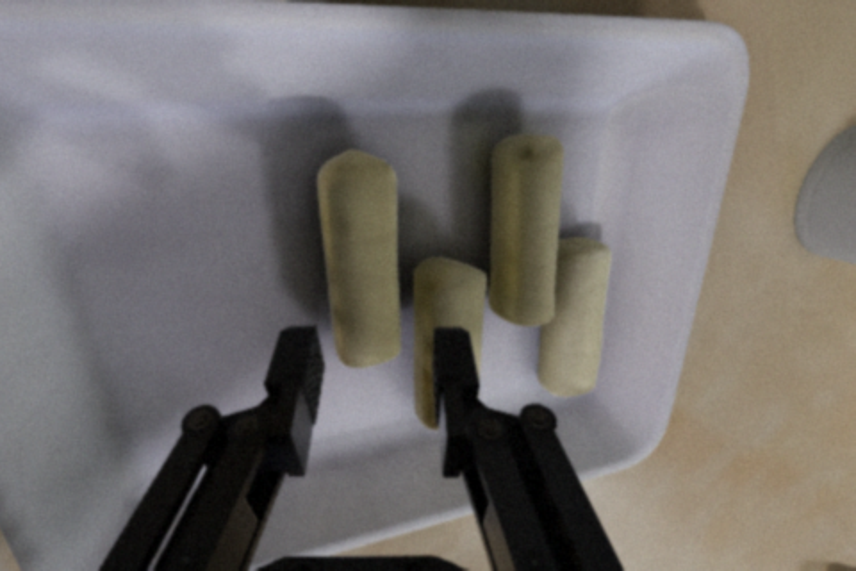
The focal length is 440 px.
The lateral move that lines the hand up with the dough roll @ 359,225 is 0.6 centimetres left.
To grasp the spot at pixel 796,99, the jaws have to slide right.
Distance from the fingertips to the spot at pixel 799,148: 22.9 centimetres.
Taken left-right from the claw, the spot at pixel 329,220 is located 1.5 centimetres left.
As far as I can tell, the dough roll @ 359,225 is 12.7 centimetres from the camera.
